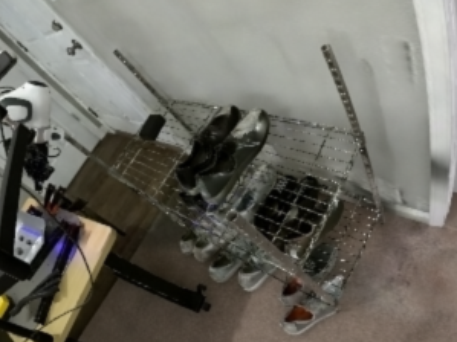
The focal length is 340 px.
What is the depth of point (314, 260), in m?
1.172
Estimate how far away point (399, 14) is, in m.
0.509
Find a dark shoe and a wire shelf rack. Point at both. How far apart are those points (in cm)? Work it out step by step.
Dark shoe: pixel (223, 180), depth ~ 91.7 cm
Wire shelf rack: pixel (263, 246), depth ~ 58.8 cm
Gap across the image ~ 9.4 cm
Depth gap = 91.7 - 58.8 = 32.9 cm
Total distance = sqrt(gap across the image**2 + depth gap**2) = sqrt(9.4**2 + 32.9**2) = 34.2 cm
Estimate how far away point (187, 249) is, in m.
1.595
